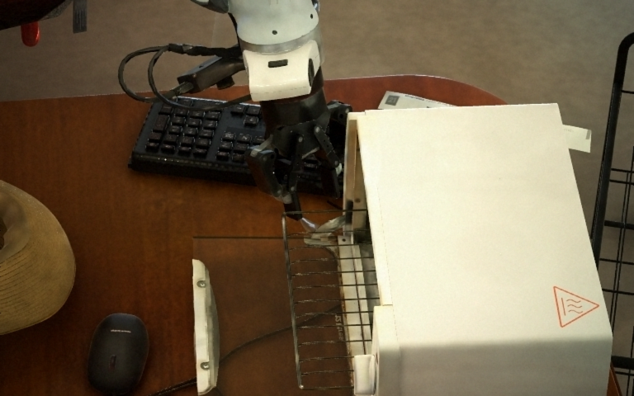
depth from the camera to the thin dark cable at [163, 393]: 225 cm
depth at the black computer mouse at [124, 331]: 227 cm
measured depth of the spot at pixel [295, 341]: 221 cm
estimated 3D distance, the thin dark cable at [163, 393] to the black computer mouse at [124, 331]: 8 cm
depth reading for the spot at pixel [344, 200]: 237 cm
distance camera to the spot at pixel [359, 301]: 232 cm
